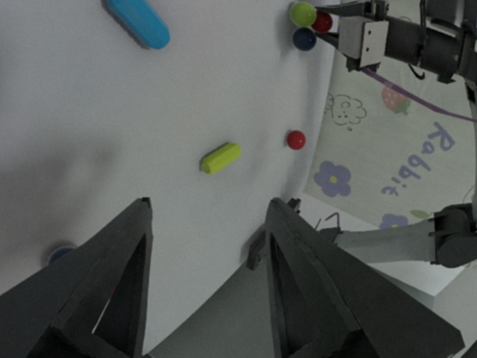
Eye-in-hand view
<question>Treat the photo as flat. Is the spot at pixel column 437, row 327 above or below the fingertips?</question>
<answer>Below</answer>
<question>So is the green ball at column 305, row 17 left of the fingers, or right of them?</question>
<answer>Right</answer>
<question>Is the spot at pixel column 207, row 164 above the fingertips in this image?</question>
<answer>Yes</answer>
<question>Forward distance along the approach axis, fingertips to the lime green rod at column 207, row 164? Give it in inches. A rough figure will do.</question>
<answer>About 5 in</answer>
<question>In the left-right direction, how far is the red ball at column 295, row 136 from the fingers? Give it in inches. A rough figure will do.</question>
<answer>Right 6 in</answer>
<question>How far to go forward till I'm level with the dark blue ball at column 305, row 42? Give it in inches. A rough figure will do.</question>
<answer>About 10 in</answer>
